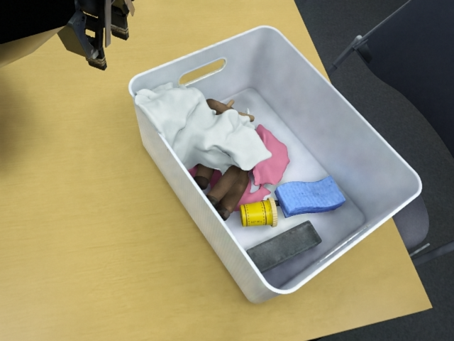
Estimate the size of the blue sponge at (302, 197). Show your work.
Actual span ≈ 11.5 cm
Opposite edges: (278, 201), (340, 191)
Span in the image = √((340 - 278)² + (201 - 191)²) = 63 px
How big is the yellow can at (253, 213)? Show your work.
Actual span ≈ 5.7 cm
Opposite edges: (240, 215), (272, 212)
Span in the image = √((272 - 240)² + (215 - 212)²) = 32 px
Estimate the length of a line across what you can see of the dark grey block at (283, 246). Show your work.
Actual span ≈ 4.3 cm
Opposite edges: (278, 234), (290, 259)
Span in the image = √((290 - 278)² + (259 - 234)²) = 28 px
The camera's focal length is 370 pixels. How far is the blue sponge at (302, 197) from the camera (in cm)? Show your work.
Depth = focal length × actual span / span in the image = 370 × 11.5 / 63 = 67.5 cm
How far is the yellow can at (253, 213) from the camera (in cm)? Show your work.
Depth = focal length × actual span / span in the image = 370 × 5.7 / 32 = 65.9 cm
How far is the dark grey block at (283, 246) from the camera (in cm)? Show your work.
Depth = focal length × actual span / span in the image = 370 × 4.3 / 28 = 56.8 cm
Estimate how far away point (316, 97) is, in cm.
64.5
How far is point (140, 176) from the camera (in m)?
0.659
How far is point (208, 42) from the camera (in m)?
0.839
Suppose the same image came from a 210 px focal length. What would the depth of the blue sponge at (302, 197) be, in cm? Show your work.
Depth = focal length × actual span / span in the image = 210 × 11.5 / 63 = 38.3 cm
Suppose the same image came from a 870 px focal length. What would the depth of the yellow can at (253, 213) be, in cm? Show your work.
Depth = focal length × actual span / span in the image = 870 × 5.7 / 32 = 155.0 cm
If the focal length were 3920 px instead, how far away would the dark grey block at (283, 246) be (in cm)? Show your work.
Depth = focal length × actual span / span in the image = 3920 × 4.3 / 28 = 602.0 cm
